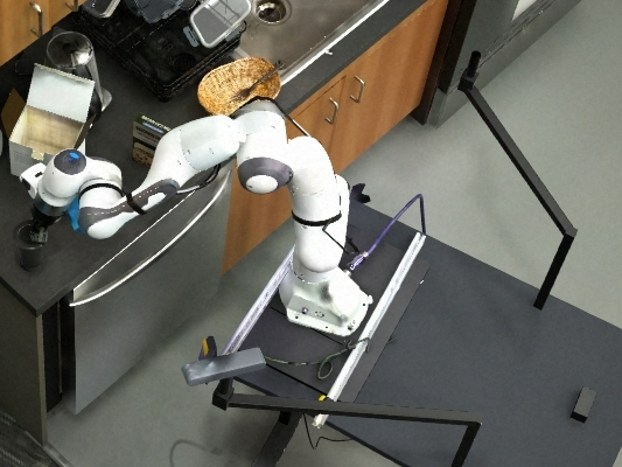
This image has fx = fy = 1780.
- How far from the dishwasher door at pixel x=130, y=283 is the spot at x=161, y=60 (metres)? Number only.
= 0.6
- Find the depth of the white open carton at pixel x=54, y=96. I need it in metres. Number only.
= 4.3
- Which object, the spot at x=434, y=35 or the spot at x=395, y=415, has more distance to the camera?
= spot at x=434, y=35
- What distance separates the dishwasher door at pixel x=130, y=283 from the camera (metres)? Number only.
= 4.6
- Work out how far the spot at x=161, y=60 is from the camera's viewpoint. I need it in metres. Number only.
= 4.6
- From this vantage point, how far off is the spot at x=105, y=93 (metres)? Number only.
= 4.6
